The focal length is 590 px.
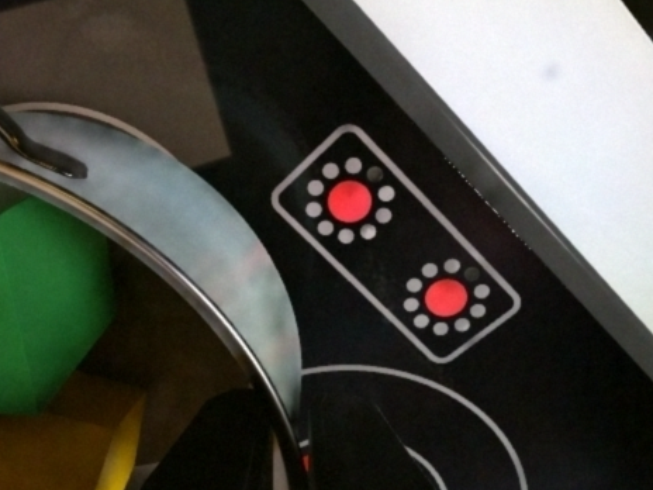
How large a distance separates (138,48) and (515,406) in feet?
0.450

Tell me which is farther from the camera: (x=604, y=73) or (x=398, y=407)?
(x=398, y=407)

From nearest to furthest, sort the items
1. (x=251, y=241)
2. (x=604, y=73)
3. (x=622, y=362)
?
1. (x=251, y=241)
2. (x=604, y=73)
3. (x=622, y=362)

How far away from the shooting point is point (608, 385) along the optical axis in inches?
6.56

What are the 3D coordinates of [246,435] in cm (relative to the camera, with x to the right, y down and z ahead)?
(-1.3, 3.0, 9.3)

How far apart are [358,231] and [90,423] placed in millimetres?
76

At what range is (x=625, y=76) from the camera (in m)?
0.141

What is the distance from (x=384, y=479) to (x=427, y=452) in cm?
10.1

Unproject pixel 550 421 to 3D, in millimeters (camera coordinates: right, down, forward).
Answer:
(63, 50, 171)

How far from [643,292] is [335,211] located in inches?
3.31

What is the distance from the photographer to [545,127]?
0.477 feet

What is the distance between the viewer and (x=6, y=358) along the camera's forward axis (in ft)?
0.325

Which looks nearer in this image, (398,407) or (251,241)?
(251,241)

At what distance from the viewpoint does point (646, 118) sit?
144mm

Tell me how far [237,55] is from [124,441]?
3.65 inches

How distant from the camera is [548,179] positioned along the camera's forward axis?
0.150 m

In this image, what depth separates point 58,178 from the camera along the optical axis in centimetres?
8.2

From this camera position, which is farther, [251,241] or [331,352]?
[331,352]

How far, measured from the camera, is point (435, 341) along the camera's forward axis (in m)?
0.163

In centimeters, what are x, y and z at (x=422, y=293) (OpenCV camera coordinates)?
(2.5, 1.3, 15.8)

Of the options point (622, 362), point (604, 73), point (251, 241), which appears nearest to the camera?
point (251, 241)

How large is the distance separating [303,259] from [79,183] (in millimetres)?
78

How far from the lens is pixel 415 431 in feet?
0.570
